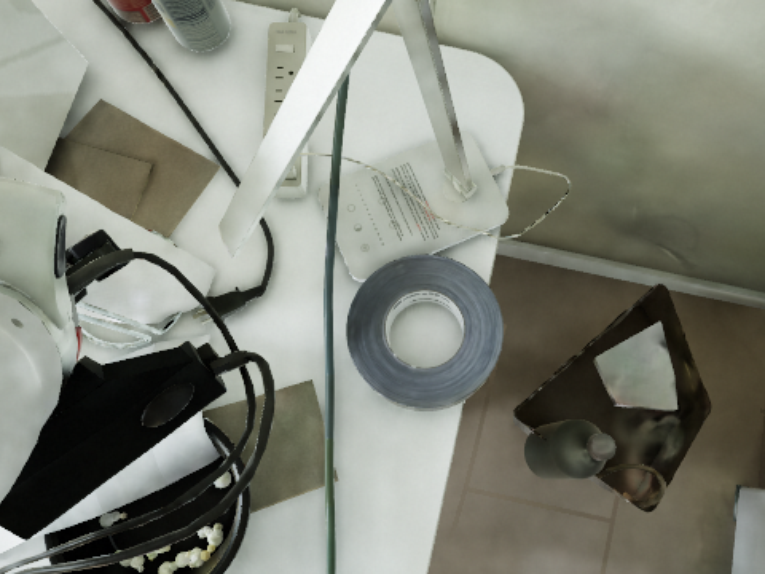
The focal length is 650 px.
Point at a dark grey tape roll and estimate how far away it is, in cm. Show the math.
Position in the image: (423, 270)
Edges: (345, 333), (503, 333)
Apparent size = 503 - 345 = 158 px
True size ≈ 15.5 cm
Distance = focal length × true size / apparent size = 650 × 15.5 / 158 = 63.8 cm
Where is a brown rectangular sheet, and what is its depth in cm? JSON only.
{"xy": [174, 182], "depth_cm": 72.1}
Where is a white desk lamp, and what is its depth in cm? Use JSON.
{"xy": [442, 172], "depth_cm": 72.6}
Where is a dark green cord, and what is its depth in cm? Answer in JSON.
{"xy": [329, 351], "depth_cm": 62.9}
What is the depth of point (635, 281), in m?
1.490
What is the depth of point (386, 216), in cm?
71.1
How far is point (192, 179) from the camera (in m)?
0.722
